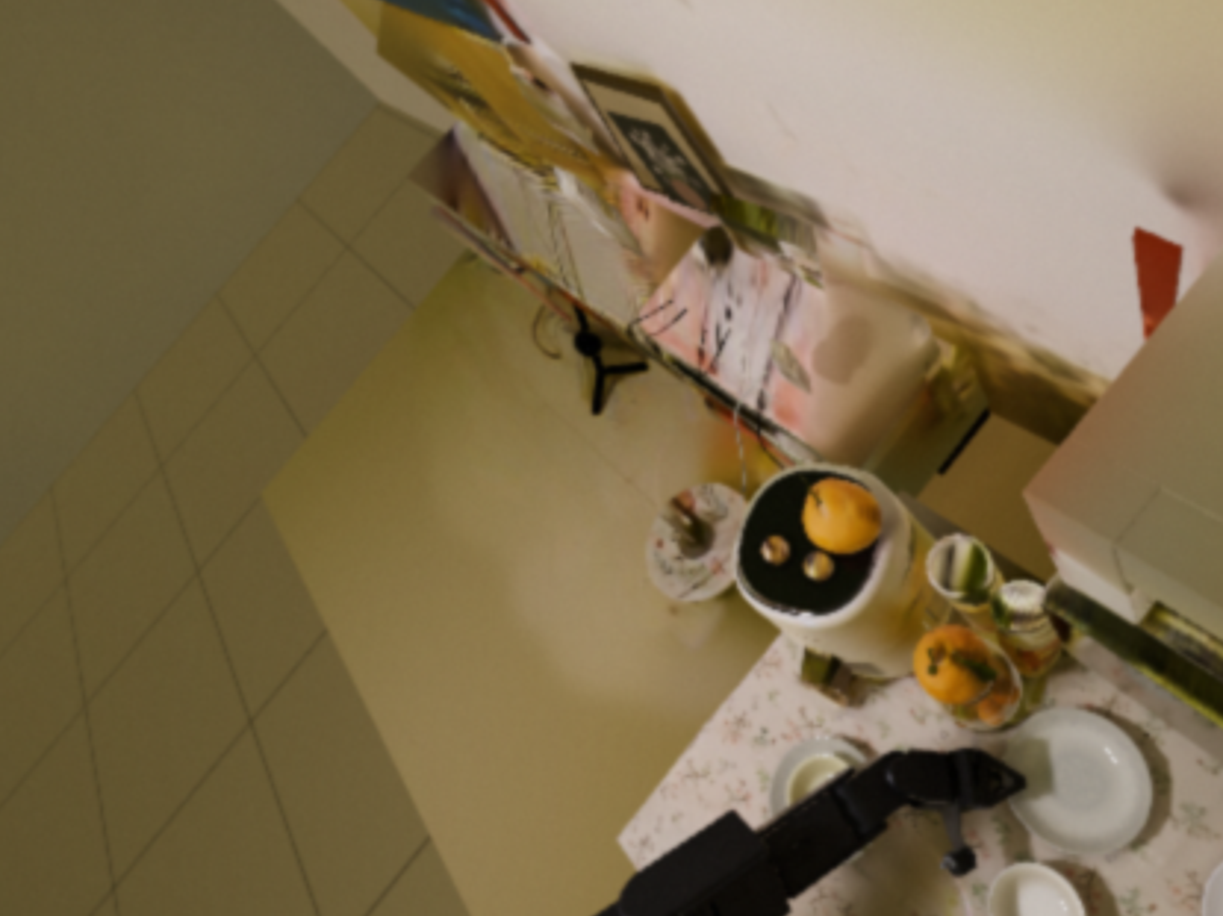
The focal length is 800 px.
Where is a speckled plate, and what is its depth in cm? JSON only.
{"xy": [1091, 773], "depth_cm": 100.7}
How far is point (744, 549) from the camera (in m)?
1.08
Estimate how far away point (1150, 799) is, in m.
0.94
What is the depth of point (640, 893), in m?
0.85
